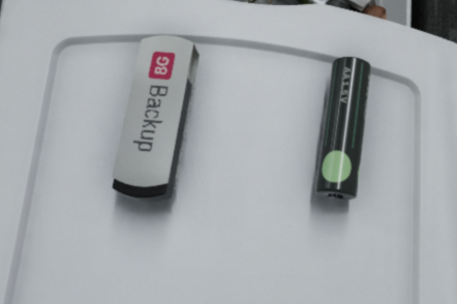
[request] Find the true width of the battery. (Unit: cm)
[reply] Width-wise, the battery comes in at 1.4 centimeters.
[request] how long is the usb stick actually, not in the image
(Unit: cm)
[reply] The actual length of the usb stick is close to 5.8 centimeters.
[request] teleop here, will the usb stick fit between the pads at 0.9 centimeters open?
[reply] nope
